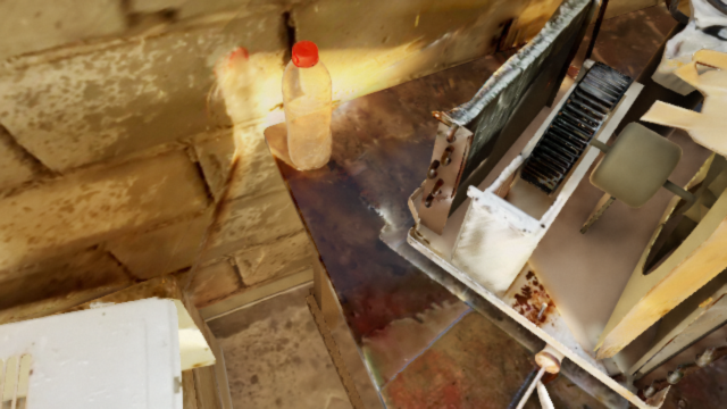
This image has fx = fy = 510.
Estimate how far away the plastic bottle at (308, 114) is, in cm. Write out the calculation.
Real size ≈ 6.1 cm
Endpoints: (285, 114), (331, 114)
Apparent size = 331 - 285 = 46 px
Depth = focal length * real size / apparent size = 510 * 6.1 / 46 = 67.6 cm
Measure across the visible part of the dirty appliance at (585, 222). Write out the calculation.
Real size ≈ 37.0 cm
Endpoints: (515, 319), (712, 50)
Apparent size = sqrt((712 - 515)^2 + (319 - 50)^2) = 333 px
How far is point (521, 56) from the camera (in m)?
0.584
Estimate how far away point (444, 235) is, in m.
0.683
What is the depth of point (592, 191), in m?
0.742
